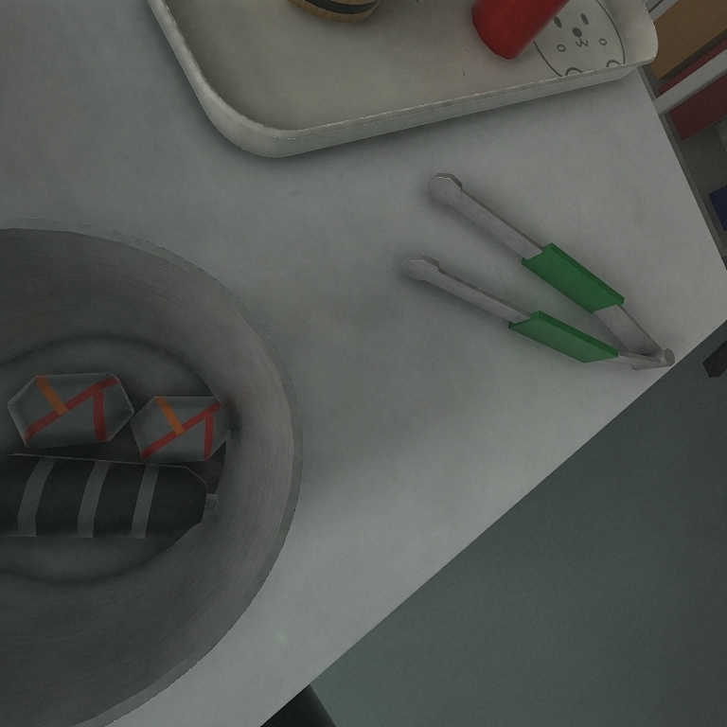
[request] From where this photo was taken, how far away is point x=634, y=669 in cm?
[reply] 121.9 cm
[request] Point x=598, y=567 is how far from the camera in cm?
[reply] 122.7 cm
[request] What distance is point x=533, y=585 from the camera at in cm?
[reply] 111.6 cm
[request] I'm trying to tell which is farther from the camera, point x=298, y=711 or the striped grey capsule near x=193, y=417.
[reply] point x=298, y=711
